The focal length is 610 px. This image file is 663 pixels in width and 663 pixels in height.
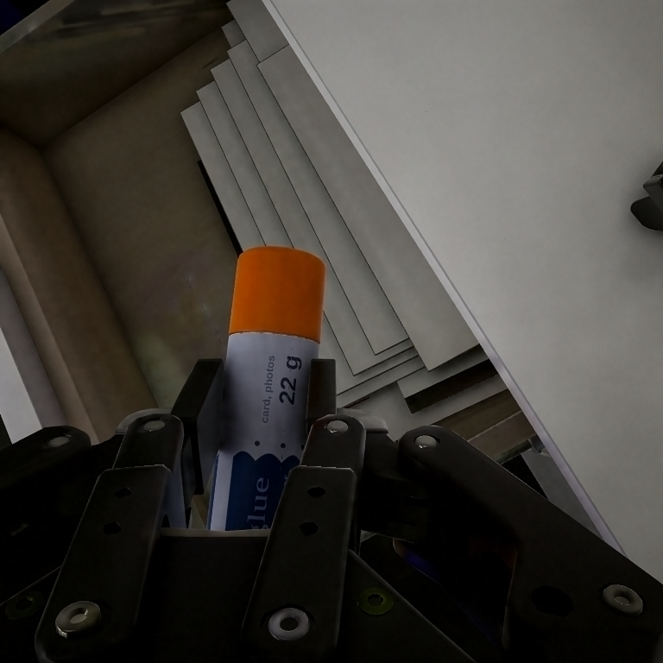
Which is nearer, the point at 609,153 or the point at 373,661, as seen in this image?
the point at 373,661

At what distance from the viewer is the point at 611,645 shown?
0.264ft

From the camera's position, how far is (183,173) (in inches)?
16.98

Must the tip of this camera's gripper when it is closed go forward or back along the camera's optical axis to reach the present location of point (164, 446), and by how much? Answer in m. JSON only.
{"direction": "back", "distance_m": 0.055}

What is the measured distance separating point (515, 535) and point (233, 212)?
335 millimetres

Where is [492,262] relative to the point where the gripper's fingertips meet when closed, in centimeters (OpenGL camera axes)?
(7.6, 4.1, -4.1)

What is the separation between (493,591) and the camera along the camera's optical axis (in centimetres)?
11.1

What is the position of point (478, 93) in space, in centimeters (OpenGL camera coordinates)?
(5.5, 8.9, -22.9)

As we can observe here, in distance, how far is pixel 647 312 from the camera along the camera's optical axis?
20.4cm

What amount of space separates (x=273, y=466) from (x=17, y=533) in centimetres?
6.1

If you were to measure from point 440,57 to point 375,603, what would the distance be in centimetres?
20.9

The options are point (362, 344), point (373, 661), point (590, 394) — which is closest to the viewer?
point (373, 661)

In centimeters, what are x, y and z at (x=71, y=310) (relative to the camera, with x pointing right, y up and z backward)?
(-15.8, 1.3, -37.1)

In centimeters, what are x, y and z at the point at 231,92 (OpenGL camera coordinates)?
(-6.7, 15.9, -40.7)

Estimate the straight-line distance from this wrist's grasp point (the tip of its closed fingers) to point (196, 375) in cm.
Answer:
2.4

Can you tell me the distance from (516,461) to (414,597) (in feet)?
0.933

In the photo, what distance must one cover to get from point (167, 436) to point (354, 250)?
25.8cm

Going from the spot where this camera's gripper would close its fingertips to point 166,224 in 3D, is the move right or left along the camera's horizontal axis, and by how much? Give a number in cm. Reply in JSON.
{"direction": "left", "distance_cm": 9.8}

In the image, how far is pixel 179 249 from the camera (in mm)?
423

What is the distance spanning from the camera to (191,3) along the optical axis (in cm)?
41.4

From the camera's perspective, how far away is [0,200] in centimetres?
36.6

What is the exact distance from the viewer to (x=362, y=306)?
0.362 m

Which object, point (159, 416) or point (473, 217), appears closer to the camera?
point (159, 416)

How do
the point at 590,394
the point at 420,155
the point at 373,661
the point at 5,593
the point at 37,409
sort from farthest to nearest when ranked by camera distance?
the point at 37,409
the point at 420,155
the point at 590,394
the point at 5,593
the point at 373,661

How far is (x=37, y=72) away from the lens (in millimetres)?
403

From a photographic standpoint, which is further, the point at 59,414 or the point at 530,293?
the point at 59,414
